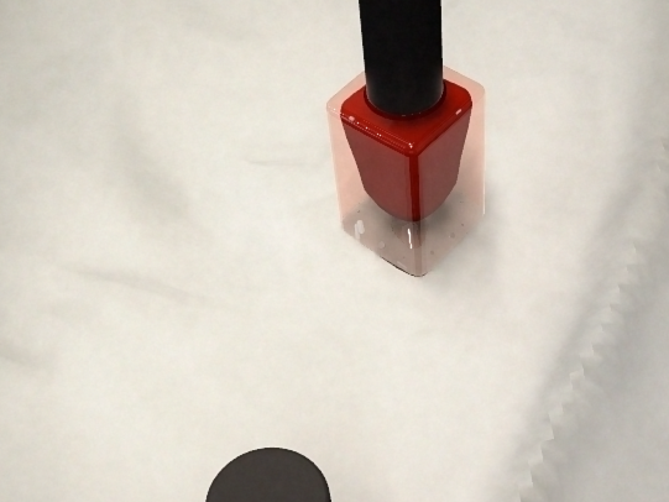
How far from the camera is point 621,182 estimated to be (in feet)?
0.940

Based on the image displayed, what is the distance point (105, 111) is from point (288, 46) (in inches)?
2.21

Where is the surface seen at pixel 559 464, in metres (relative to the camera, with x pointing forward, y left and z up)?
(0.234, -0.045, -0.043)

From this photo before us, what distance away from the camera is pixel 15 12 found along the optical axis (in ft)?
1.197

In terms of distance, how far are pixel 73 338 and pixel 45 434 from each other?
2.5 cm

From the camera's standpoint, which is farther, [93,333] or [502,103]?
[502,103]

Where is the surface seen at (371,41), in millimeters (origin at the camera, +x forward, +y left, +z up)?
(238, -8, 43)

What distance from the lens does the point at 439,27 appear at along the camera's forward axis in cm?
23.9

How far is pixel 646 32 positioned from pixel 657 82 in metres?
0.026

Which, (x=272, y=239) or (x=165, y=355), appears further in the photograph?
(x=272, y=239)

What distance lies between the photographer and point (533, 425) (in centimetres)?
24.1

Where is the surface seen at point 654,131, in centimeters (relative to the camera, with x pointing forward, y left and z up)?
(28.9, -8.0, 3.0)

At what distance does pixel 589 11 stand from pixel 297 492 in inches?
8.72

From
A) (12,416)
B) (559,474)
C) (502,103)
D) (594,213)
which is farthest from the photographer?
(502,103)

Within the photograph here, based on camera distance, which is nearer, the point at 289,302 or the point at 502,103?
the point at 289,302

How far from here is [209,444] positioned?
248mm

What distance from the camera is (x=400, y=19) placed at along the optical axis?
231 millimetres

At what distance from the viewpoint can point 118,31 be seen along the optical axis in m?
0.348

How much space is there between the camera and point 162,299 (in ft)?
0.894

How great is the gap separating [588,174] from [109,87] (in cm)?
13.9

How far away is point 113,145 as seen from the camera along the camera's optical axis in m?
0.318

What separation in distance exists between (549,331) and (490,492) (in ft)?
0.144

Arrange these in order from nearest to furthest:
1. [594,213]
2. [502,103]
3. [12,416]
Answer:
[12,416]
[594,213]
[502,103]
